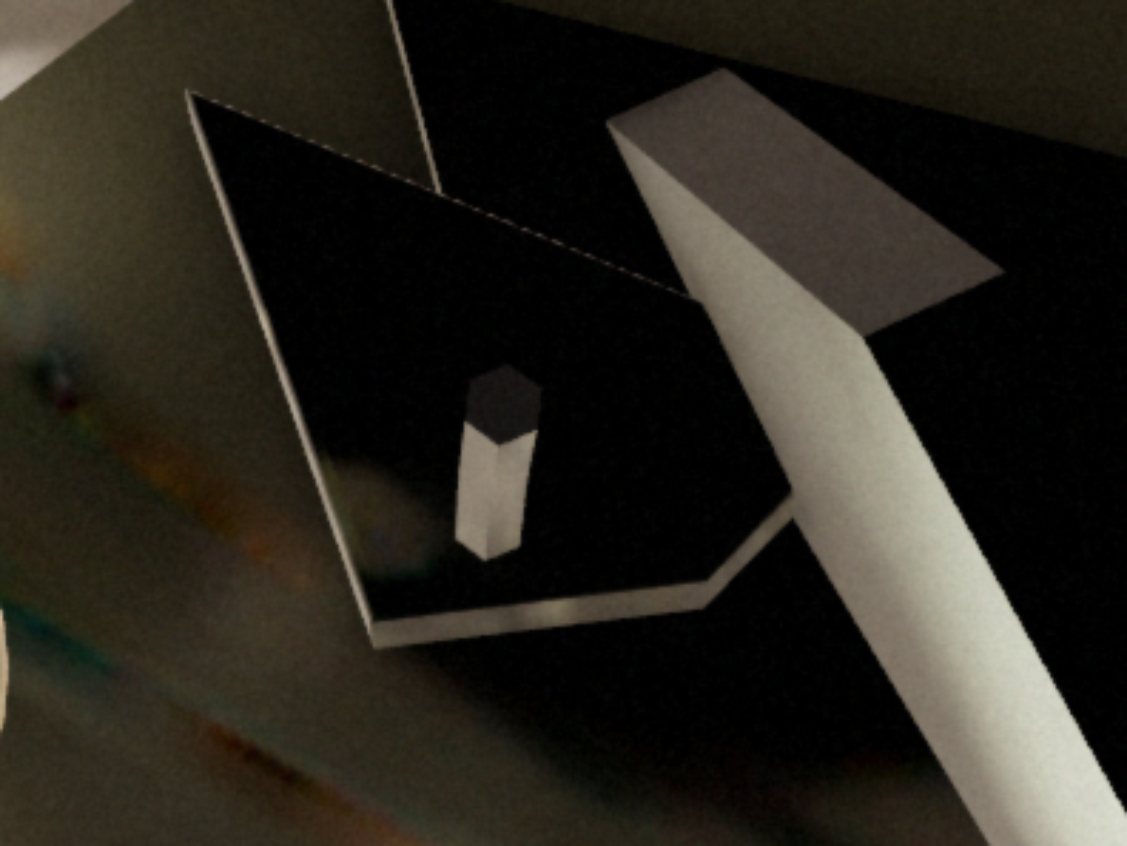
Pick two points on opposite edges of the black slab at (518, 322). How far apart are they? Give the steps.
Actual span ≈ 8.4 cm
Endpoints: (290, 402), (645, 279)
Span in pixels = √((645 − 290)² + (402 − 279)²) = 376 px
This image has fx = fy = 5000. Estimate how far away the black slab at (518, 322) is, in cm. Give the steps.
Distance from the camera = focal length × actual span ÷ span in pixels = 5000 × 8.4 ÷ 376 = 111.7 cm
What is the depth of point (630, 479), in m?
1.109
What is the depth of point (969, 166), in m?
1.143
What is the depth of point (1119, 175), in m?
1.144
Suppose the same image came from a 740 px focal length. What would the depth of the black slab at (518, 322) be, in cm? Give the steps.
Distance from the camera = focal length × actual span ÷ span in pixels = 740 × 8.4 ÷ 376 = 16.5 cm
